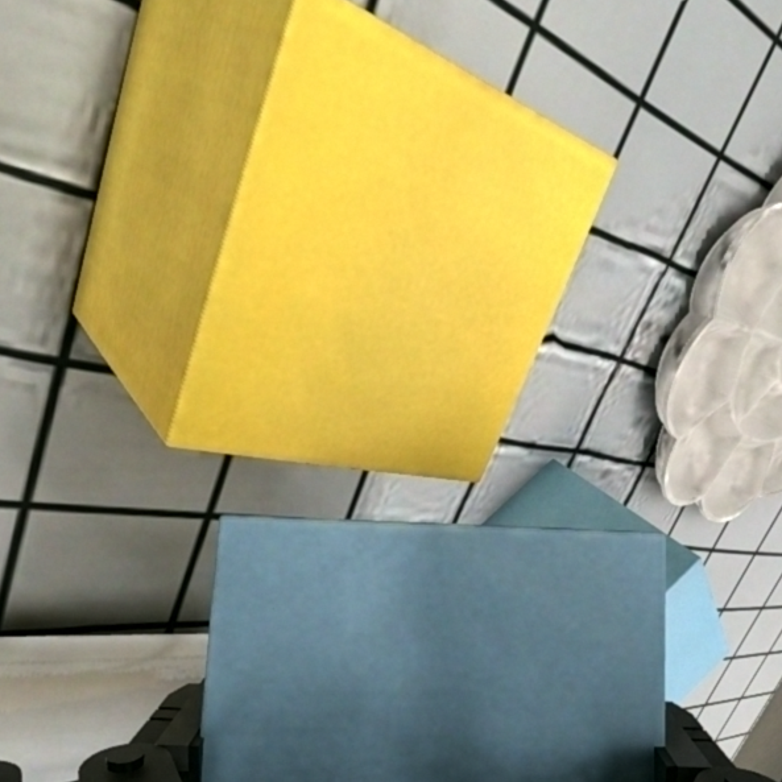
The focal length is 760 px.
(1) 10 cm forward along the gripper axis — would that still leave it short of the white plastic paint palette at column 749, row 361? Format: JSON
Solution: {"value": true}
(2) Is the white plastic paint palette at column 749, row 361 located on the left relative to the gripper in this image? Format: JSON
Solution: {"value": false}
